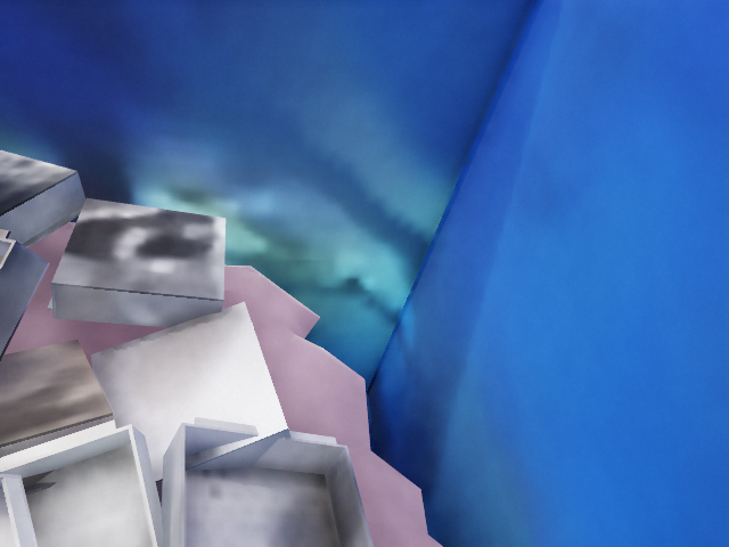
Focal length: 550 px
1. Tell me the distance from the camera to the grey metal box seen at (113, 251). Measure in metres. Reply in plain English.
I'd say 0.154 meters.
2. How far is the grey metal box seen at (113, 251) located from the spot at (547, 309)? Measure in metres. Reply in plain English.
About 0.136 meters, straight-line.
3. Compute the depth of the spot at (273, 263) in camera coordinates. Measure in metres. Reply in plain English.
Maybe 0.287 meters.
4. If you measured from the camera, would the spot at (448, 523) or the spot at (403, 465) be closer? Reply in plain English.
The closer one is the spot at (448, 523).
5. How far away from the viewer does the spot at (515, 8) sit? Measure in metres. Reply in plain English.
Looks like 0.214 meters.
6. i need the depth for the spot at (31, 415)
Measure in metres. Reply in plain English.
Depth: 0.118 meters.
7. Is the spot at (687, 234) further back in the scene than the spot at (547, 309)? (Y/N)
N
